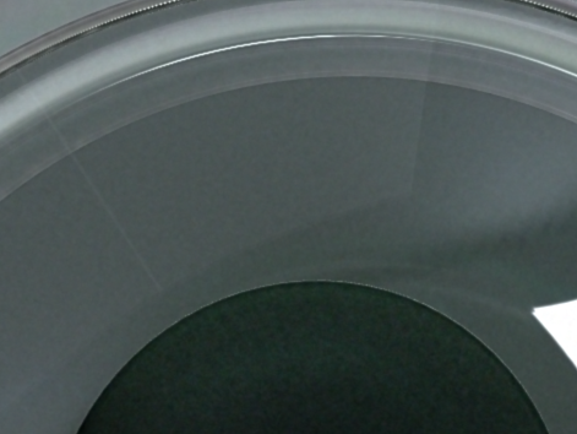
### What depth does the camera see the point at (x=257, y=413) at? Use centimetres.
around 9.7 cm

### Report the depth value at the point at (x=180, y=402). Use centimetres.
around 9.9 cm

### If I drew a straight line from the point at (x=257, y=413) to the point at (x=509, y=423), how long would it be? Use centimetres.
around 2.4 cm

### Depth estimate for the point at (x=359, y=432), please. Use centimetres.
around 9.5 cm

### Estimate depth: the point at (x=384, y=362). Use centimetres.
around 9.8 cm

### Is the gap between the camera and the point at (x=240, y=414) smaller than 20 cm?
yes

